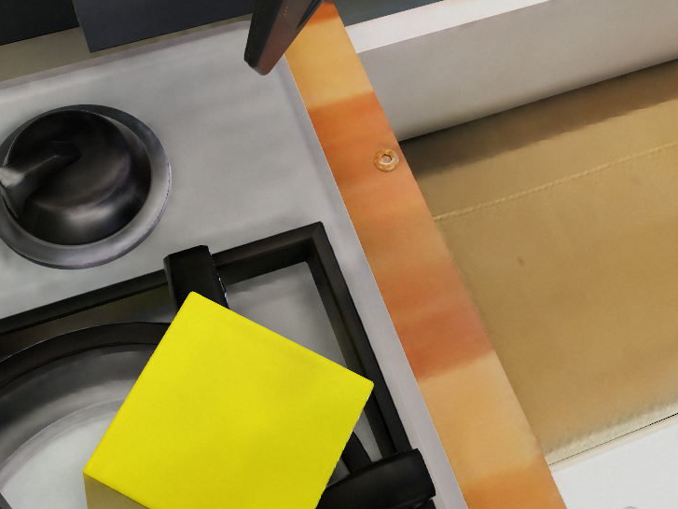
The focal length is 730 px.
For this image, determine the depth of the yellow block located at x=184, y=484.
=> around 12.8 cm
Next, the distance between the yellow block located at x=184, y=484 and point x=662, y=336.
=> around 24.4 cm
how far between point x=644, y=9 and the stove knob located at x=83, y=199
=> around 23.8 cm
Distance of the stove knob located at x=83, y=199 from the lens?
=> around 18.0 cm
